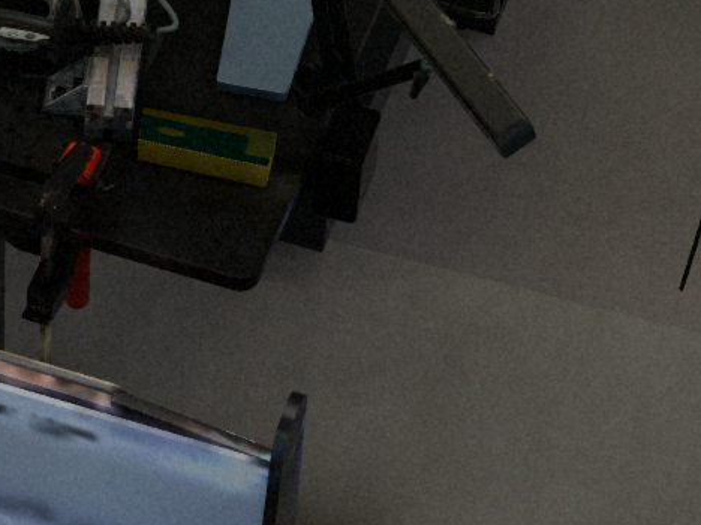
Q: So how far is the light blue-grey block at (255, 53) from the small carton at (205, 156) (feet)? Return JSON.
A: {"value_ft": 0.5}
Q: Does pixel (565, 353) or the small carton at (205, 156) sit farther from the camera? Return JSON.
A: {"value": "pixel (565, 353)"}
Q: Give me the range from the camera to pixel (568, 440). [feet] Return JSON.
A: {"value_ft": 11.5}
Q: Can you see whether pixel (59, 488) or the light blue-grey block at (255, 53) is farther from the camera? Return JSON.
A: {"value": "light blue-grey block at (255, 53)"}
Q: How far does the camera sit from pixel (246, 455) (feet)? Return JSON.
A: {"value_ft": 7.1}
